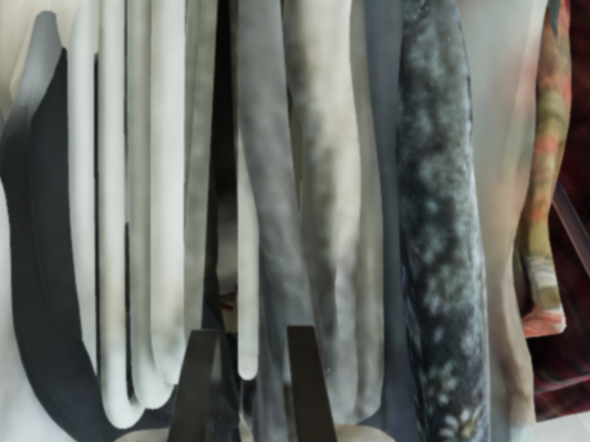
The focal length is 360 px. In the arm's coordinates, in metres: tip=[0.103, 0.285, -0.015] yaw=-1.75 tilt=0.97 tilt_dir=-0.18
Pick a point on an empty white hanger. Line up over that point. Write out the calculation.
Empty white hanger: pixel (246, 294)
Going straight down, the gripper lands at: (249, 364)
Offset right in the image ≈ -0.002 m
Offset up in the image ≈ 0.021 m
Image right, in the arm's axes = (cos(yaw), sin(yaw)) = (cos(-1.75), sin(-1.75)) = (-0.178, -0.984)
Image up, in the arm's axes = (-sin(yaw), cos(yaw)) = (0.984, -0.178)
Move = offset right × image right + offset up × image up = -0.002 × (-0.178, -0.984) + 0.021 × (0.984, -0.178) = (0.021, -0.002) m
Target = tip + move = (0.103, 0.285) + (0.021, -0.002) = (0.124, 0.283) m
Distance to move = √(0.021² + (-0.002)²) = 0.021 m
Lined up already (within 0.02 m)? 0.021 ≥ 0.02, so no
